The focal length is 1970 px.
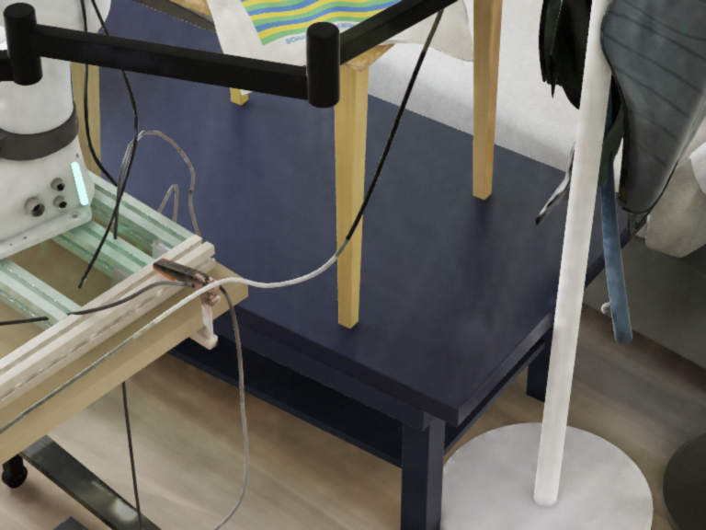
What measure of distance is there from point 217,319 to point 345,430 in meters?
0.302

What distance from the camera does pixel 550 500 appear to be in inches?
130.08

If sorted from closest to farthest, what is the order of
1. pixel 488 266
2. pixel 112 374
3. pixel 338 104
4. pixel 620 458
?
pixel 112 374
pixel 338 104
pixel 488 266
pixel 620 458

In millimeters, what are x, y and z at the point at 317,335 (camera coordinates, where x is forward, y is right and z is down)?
(3045, -55, 109)

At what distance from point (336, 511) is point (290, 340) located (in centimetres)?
40.8

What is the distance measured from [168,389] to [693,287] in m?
0.955

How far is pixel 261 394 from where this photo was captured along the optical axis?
131.76 inches

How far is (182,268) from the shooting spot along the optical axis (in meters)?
2.576

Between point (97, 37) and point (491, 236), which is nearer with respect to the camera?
point (97, 37)

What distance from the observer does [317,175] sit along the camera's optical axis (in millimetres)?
3360

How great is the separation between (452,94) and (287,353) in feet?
2.358

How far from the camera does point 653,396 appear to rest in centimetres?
354.8

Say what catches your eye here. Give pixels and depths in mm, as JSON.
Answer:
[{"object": "coat stand", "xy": [585, 471], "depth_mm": 3374}]

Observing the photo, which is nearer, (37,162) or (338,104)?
(37,162)

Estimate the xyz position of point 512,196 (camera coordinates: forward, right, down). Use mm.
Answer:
(3316, 268, -115)

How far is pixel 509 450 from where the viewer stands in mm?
3414

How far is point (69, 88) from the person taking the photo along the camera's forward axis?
2605 millimetres

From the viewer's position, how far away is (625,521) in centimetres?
328.5
